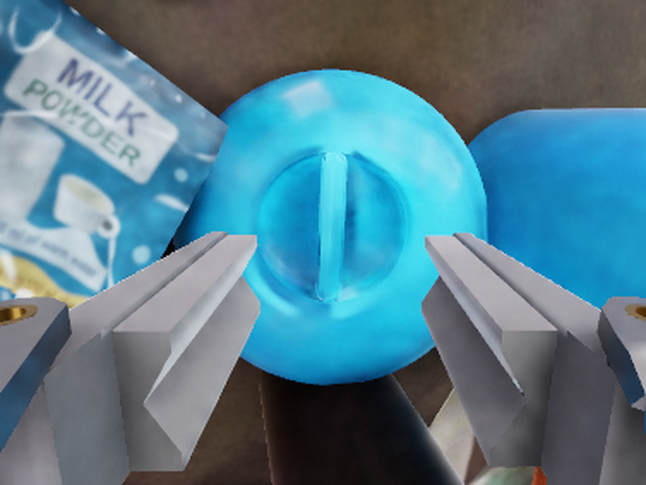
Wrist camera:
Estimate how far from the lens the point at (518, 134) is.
7.2 inches.
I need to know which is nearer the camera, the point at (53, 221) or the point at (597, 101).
The point at (53, 221).
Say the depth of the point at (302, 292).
6.3 inches.
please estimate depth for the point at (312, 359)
6.6 inches.
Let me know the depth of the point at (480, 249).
3.4 inches.
